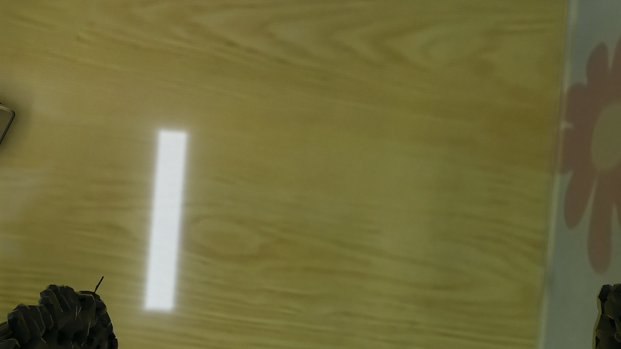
The distance between the lens and the spot at (378, 119) is 34 cm.
The spot at (566, 265) and the spot at (310, 198) are 18 cm apart.
The straight-line distance between the spot at (378, 119) and the spot at (170, 79) is 16 cm.
The camera is separated from the spot at (80, 317) by 7 cm.
The spot at (80, 317) and the spot at (151, 153) are 29 cm apart.
The photo places the spot at (48, 9) at a depth of 35 cm.
